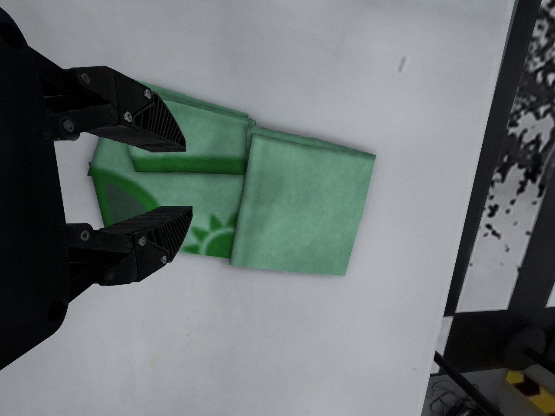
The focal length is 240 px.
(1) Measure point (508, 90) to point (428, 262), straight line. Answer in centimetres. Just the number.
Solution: 138.3
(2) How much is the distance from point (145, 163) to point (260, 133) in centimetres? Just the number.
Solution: 11.8
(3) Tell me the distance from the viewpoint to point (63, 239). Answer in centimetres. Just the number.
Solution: 6.9
